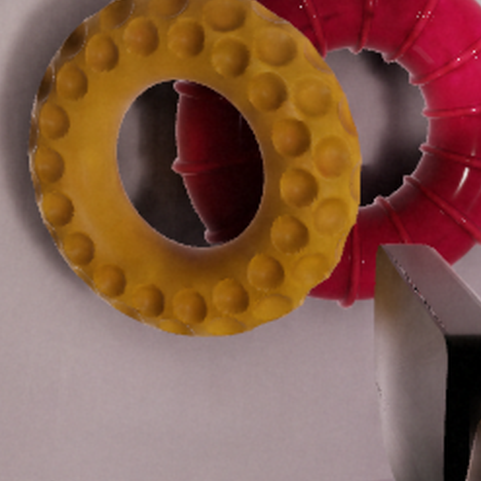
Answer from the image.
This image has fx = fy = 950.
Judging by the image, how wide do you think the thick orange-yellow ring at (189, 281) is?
about 0.087 meters
